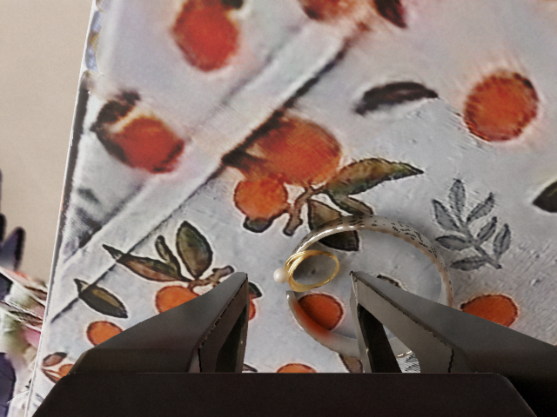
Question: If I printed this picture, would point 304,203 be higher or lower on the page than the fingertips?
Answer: Point 304,203 is higher in the picture.

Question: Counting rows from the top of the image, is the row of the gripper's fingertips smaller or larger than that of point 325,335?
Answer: The row number is smaller for the gripper's fingertips.

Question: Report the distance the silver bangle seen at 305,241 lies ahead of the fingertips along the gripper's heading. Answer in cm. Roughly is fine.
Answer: I'd say 1 centimetre.

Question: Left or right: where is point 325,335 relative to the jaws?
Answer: Point 325,335? right.

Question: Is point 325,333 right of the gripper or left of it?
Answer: From what I can see, right.

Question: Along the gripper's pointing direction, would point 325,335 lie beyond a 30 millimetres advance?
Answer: No

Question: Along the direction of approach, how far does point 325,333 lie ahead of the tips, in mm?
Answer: 14 millimetres ahead.

